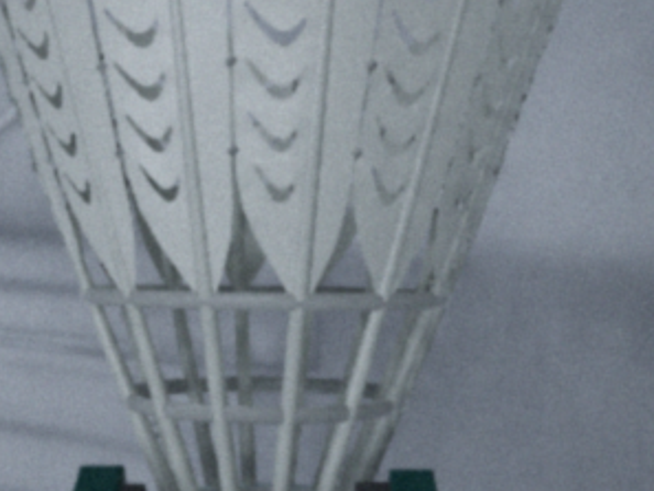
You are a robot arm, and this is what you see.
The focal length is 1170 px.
* **proximity winner the surface at (355, 478) vs the surface at (393, 452):** surface at (355, 478)
* **the surface at (135, 62) to the surface at (536, 36) straight line (centimeters):** 3.7
* **depth of the surface at (296, 311) (centimeters):** 9.9
